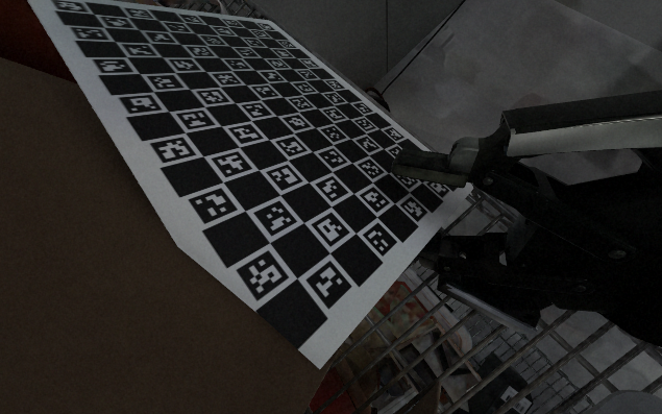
What is the depth value of the checkerboard patterned board at <266, 139>? Answer in cm. Digits only.
Answer: 14.0
camera to the spot at pixel <631, 47> distance pls
Answer in cm. Digits only.
Answer: 78.7
The spot at pixel <621, 46> or the spot at pixel <489, 167>: which one is farther away from the camera?
Answer: spot at pixel <621, 46>
Estimate the distance from the camera to the spot at pixel <521, 365>. Answer in cm. Digits only.
Answer: 73.2
Is the separation between the spot at pixel <54, 50> and the camera under 10 centimeters? Yes or no?
Answer: No
The checkerboard patterned board at <266, 139> and the spot at pixel <509, 216>: distance? Answer in cm. Digits only.
Answer: 19.6
